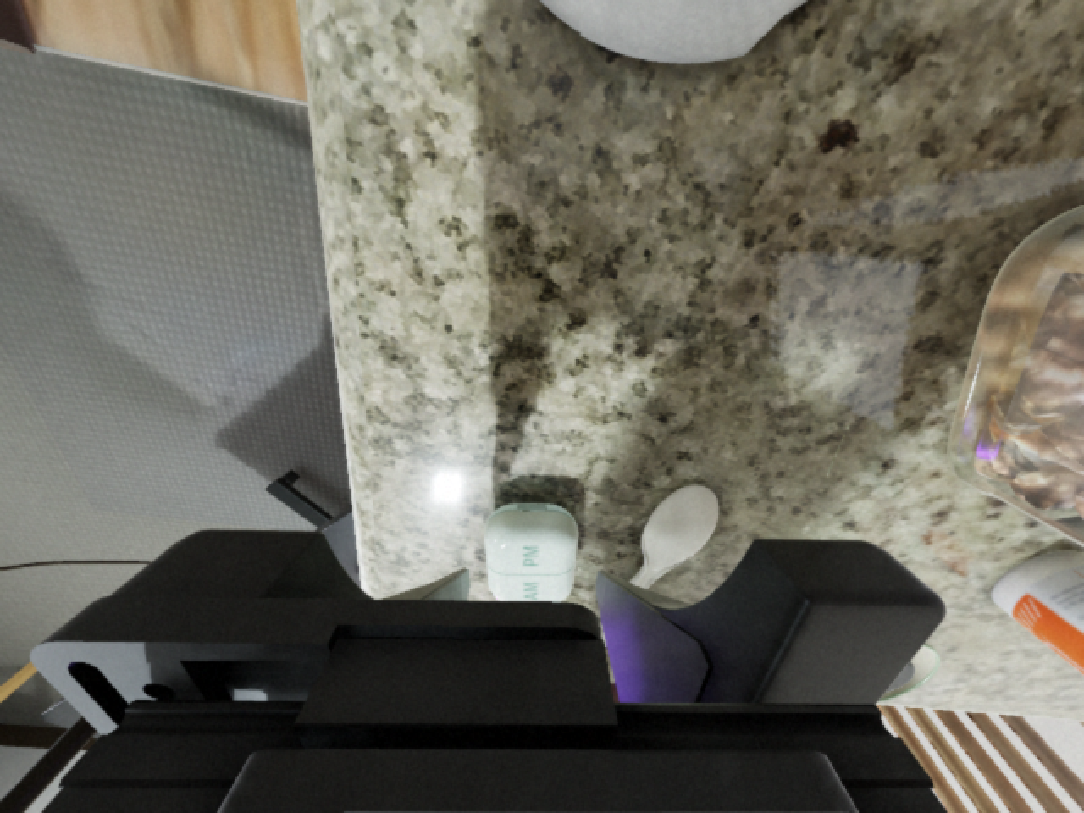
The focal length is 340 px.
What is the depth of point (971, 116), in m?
0.104
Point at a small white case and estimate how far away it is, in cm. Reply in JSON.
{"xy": [537, 564], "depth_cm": 16.0}
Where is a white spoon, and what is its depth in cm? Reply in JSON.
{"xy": [680, 515], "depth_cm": 16.3}
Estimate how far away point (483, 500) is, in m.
0.170
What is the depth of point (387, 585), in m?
0.198
